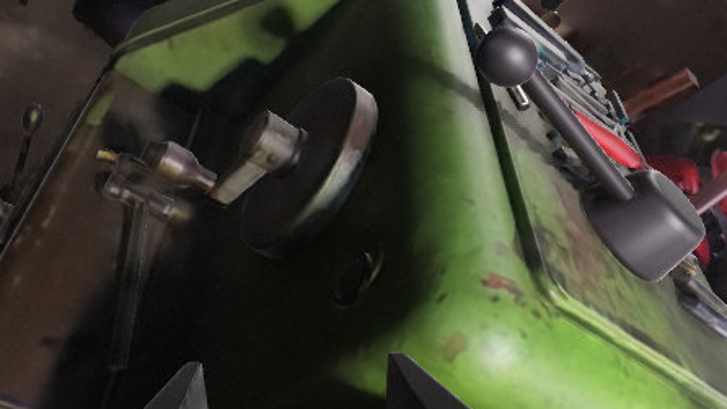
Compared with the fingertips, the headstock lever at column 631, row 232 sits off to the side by 9.4 in right.
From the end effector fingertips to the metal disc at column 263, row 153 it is 15.3 in.
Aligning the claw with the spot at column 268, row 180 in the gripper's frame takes 0.4 in left and 5.4 in down.
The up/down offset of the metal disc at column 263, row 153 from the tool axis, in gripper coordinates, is 3.7 in down.
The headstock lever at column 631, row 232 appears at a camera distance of 15.4 in.
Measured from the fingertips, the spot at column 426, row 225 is 10.1 in away.
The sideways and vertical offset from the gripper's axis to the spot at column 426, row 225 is 3.5 in right and 3.3 in down.
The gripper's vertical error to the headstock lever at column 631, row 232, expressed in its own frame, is 4.2 in down.
